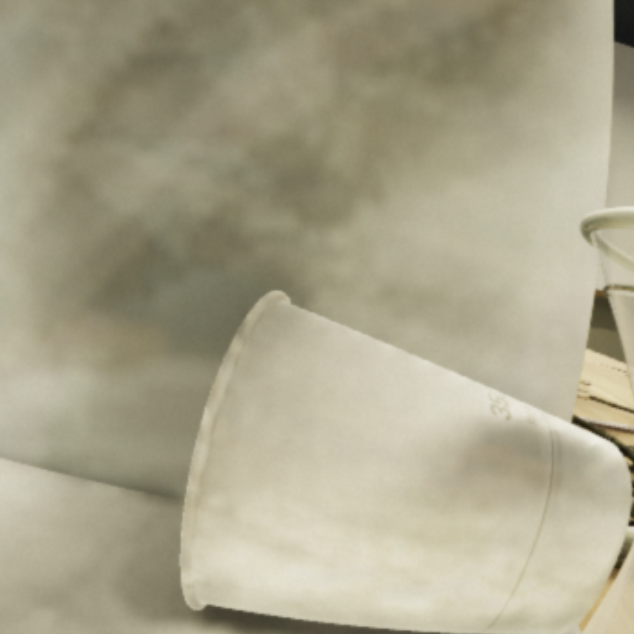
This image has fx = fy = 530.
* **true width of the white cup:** 7.2 cm.
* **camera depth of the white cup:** 11.6 cm.
